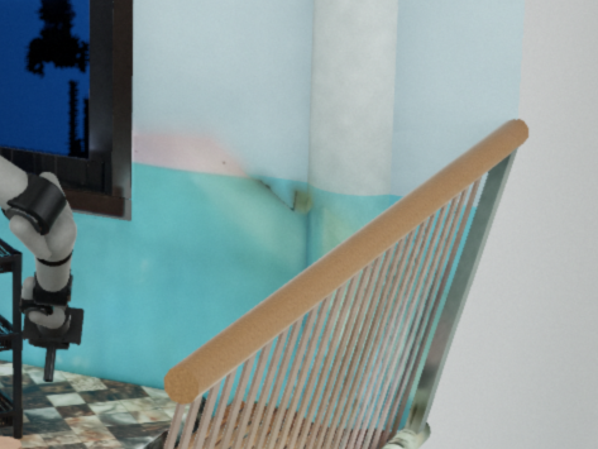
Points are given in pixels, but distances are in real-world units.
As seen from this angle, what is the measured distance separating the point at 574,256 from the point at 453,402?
886mm

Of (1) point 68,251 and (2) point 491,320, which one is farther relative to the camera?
(2) point 491,320

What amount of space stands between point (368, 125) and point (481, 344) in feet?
2.794

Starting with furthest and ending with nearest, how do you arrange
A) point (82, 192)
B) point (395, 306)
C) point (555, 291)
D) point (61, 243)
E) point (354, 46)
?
point (555, 291)
point (82, 192)
point (354, 46)
point (395, 306)
point (61, 243)

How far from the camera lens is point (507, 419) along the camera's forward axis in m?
5.425

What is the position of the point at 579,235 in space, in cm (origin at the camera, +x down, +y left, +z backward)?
(2.7, -67.4, -579.6)

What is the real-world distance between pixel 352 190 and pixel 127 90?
1.673 ft

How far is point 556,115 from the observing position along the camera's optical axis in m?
5.455

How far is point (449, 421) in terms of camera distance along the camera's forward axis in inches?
197.20

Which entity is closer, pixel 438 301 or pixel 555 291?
pixel 438 301

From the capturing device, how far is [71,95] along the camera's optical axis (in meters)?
4.769

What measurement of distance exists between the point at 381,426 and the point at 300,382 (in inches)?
27.56

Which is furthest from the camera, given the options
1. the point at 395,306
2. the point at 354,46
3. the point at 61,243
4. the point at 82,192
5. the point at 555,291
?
the point at 555,291

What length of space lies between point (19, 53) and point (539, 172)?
1.263m

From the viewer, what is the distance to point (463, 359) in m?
5.040

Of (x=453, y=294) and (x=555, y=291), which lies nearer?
(x=453, y=294)

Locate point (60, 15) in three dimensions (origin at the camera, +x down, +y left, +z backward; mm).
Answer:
(-410, 470, -4731)

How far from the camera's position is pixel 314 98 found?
4.510m

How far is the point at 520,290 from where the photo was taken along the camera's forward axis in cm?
537.3

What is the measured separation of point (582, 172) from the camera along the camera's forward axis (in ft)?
18.816

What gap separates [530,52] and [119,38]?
0.994m

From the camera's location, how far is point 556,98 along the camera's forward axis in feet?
17.827

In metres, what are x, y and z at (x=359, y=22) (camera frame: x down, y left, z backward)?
(-0.370, -0.111, -4.407)
